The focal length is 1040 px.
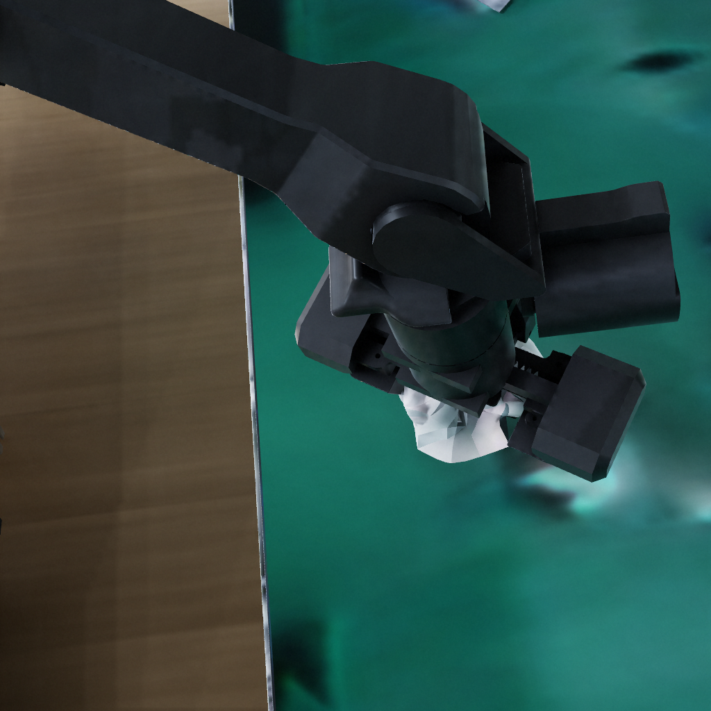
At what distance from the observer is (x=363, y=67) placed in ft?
1.331

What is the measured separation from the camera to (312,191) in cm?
39.4

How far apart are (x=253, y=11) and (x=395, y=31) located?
133mm

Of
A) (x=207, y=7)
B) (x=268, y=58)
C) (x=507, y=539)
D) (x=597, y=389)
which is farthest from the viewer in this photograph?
(x=207, y=7)

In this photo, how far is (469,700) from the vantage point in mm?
557

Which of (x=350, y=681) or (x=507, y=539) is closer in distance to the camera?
(x=350, y=681)

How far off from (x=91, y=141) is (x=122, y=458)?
0.711 m

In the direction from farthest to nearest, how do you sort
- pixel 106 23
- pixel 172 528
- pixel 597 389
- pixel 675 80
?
pixel 172 528, pixel 675 80, pixel 597 389, pixel 106 23

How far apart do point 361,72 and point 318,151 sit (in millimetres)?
44

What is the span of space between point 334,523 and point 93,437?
0.983 metres

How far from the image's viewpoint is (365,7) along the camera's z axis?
930 millimetres

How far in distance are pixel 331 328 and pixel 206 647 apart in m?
0.868

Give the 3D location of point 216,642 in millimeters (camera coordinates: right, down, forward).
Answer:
(-178, 368, 1330)

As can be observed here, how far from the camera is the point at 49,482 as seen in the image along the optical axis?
58.72 inches

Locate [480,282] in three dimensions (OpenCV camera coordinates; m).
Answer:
(0.050, -0.029, 0.415)

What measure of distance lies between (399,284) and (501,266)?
0.054 m

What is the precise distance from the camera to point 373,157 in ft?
1.237

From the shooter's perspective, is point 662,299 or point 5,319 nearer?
point 662,299

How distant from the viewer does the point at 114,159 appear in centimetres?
189.9

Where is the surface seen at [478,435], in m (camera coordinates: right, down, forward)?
(0.070, 0.045, 0.594)

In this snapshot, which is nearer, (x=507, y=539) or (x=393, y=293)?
(x=393, y=293)

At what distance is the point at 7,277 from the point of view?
173.9 cm

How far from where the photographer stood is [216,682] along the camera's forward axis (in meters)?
1.299
